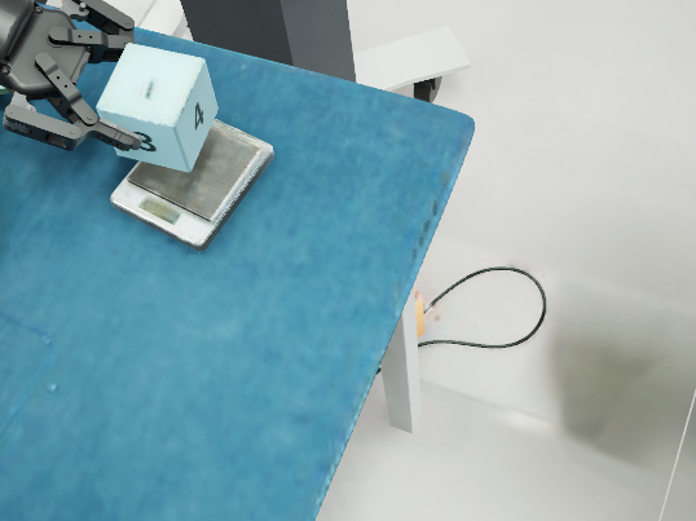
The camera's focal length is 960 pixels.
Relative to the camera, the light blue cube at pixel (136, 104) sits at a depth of 75 centimetres.
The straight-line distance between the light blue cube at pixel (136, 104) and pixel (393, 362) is 62 centimetres.
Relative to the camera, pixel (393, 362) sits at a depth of 127 centimetres.
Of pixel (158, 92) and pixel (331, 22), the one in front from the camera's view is pixel (158, 92).
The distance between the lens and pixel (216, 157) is 87 centimetres.
